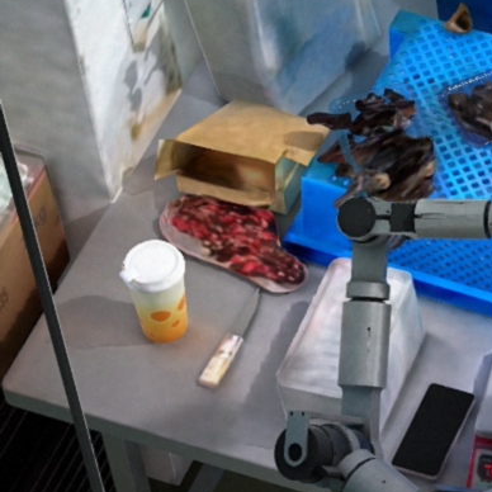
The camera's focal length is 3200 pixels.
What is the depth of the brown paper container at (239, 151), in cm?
495.7
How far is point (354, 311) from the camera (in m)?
4.272
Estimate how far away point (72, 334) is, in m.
4.815
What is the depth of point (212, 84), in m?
5.117
